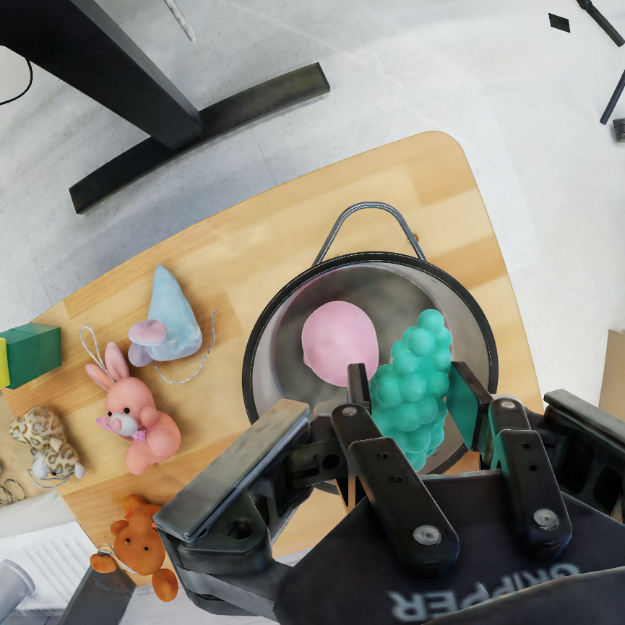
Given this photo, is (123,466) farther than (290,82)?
No

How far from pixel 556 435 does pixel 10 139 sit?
1.205 m

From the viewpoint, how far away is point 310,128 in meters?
0.771

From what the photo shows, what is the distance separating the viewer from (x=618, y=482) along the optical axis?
86mm

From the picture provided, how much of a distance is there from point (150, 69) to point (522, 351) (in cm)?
58.0

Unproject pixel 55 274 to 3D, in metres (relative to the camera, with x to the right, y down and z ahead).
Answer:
(-0.614, -0.099, 0.826)

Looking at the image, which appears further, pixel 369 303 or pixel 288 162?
pixel 288 162

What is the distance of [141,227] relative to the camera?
808mm

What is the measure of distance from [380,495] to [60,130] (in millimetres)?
1055

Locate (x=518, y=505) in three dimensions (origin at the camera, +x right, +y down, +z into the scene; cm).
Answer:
(4.3, 4.0, 6.9)

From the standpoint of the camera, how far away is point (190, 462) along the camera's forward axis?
26.6 centimetres

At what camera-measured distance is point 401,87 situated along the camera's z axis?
0.752 metres

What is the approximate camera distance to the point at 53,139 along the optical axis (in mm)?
777

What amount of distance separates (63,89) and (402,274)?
100.2 cm

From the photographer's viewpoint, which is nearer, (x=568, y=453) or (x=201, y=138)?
(x=568, y=453)

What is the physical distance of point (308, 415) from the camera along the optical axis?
0.257 m

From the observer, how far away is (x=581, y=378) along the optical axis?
83.6 cm

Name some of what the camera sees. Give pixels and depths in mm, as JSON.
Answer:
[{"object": "light blue plush toy", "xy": [167, 311], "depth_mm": 224}, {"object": "salmon pink plush toy", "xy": [121, 408], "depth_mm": 225}, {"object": "leopard print plush toy", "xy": [28, 430], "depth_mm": 239}, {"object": "orange plush animal", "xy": [144, 545], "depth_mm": 221}]
